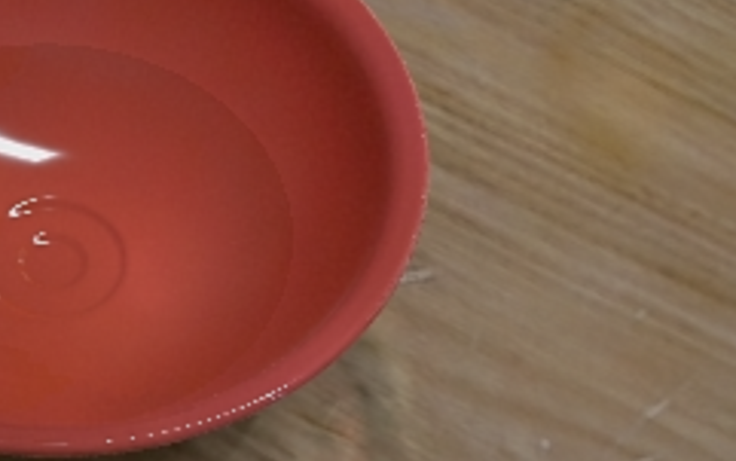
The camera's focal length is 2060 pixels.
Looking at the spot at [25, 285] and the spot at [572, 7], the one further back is the spot at [572, 7].
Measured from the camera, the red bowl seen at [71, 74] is 510 millimeters away.
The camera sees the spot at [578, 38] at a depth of 564 millimeters.
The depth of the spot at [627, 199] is 532 millimeters.
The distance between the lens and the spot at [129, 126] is 508 millimeters.
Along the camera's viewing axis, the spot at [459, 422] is 483 millimeters out.
